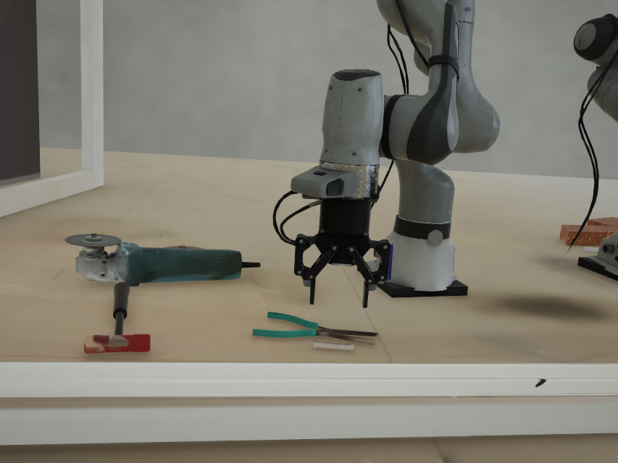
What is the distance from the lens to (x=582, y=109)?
1.514 meters

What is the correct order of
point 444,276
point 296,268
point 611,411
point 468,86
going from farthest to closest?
point 444,276, point 468,86, point 296,268, point 611,411

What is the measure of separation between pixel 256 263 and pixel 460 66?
572 mm

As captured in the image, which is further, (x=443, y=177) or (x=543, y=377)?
(x=443, y=177)

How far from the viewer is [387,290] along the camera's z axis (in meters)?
1.275

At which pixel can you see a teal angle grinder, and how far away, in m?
(161, 260), 1.226 m

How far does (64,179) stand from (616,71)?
1.704 meters

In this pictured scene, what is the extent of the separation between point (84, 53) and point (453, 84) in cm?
172.9

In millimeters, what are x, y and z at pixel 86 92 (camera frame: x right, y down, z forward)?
(-811, -509, 2286)

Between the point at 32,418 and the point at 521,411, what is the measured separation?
1.764ft

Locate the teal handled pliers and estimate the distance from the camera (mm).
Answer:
(331, 333), 1014 mm

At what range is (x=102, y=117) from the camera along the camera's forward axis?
2380mm

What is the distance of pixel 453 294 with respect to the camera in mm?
1290

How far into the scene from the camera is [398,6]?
3.124 ft

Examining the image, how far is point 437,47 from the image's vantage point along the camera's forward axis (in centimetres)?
93.4

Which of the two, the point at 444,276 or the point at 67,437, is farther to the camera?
the point at 444,276

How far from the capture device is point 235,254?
4.247ft

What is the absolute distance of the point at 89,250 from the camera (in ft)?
3.899

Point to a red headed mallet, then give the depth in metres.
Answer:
(95, 347), 0.883 metres

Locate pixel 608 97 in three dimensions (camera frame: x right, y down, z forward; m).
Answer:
(0.747, -0.335, 1.547)
